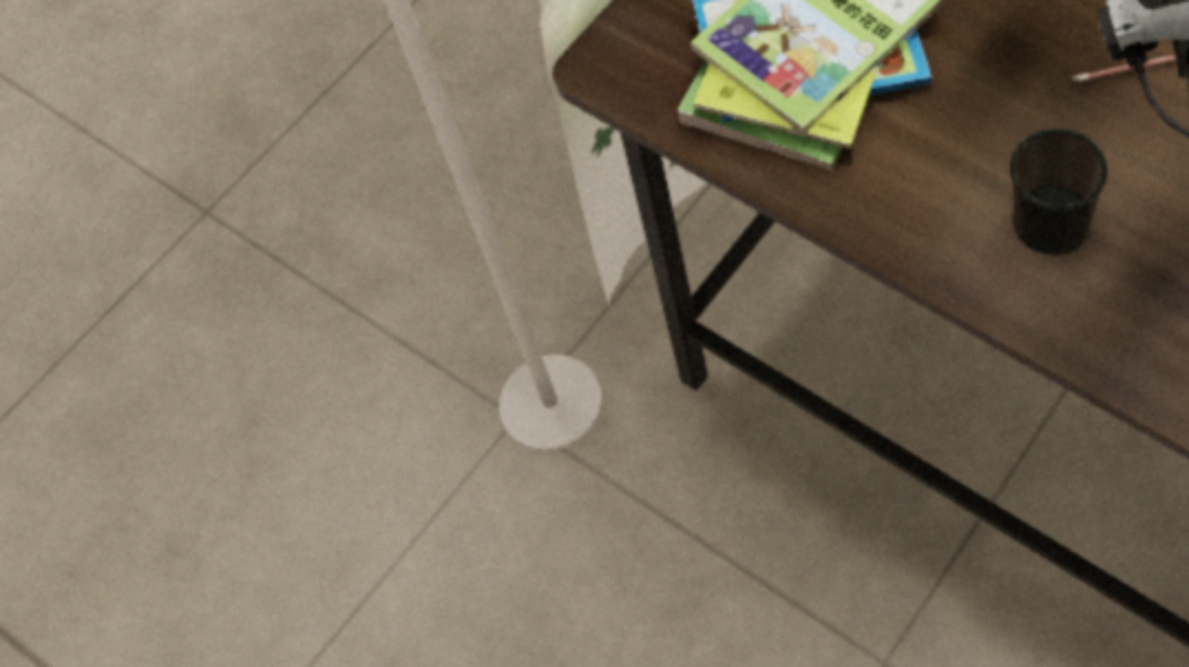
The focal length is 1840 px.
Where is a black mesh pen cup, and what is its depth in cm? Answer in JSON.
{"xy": [1053, 160], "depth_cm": 176.3}
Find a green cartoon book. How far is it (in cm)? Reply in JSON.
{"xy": [796, 32], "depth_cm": 185.7}
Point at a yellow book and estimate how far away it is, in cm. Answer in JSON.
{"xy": [734, 100], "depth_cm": 182.7}
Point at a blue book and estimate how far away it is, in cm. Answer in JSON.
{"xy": [893, 67], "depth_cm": 186.3}
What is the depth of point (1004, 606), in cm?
231.6
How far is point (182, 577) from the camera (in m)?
2.398
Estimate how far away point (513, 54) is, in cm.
285.5
